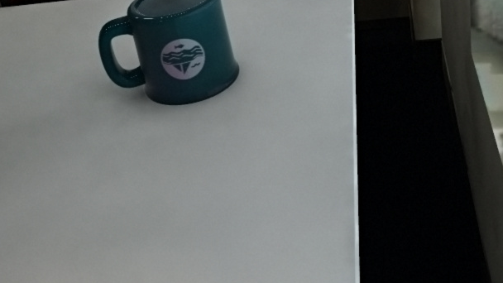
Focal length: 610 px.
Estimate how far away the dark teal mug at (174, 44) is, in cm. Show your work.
Real size ≈ 13.0 cm
Edges: (102, 64), (228, 31)
Apparent size = √((228 - 102)² + (64 - 31)²) = 130 px
Distance from the camera = focal length · real size / apparent size = 610 · 13.0 / 130 = 61.0 cm
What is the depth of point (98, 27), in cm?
82.8
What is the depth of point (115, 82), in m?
0.62
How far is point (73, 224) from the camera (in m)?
0.47
